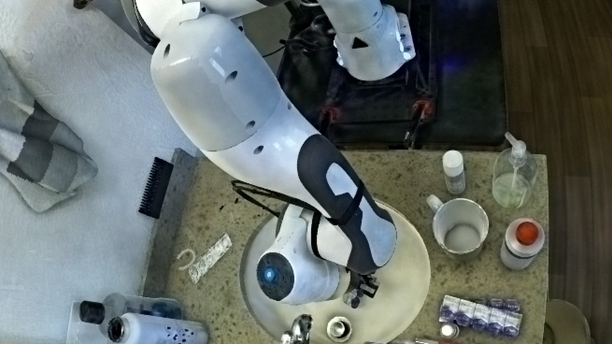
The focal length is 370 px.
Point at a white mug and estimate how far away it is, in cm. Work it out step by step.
Position in the image: (468, 236)
Endpoints: (432, 231), (487, 219)
Size in pixels = √((487 − 432)² + (231 − 219)²) = 56 px
True size ≈ 9.2 cm
Depth = focal length × true size ÷ size in pixels = 370 × 9.2 ÷ 56 = 60.8 cm
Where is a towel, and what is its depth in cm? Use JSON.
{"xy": [18, 150], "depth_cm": 45.6}
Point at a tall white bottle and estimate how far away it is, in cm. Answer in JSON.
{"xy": [154, 330], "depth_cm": 64.7}
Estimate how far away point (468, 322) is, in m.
0.61
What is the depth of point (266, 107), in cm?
33.2
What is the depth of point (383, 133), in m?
0.80
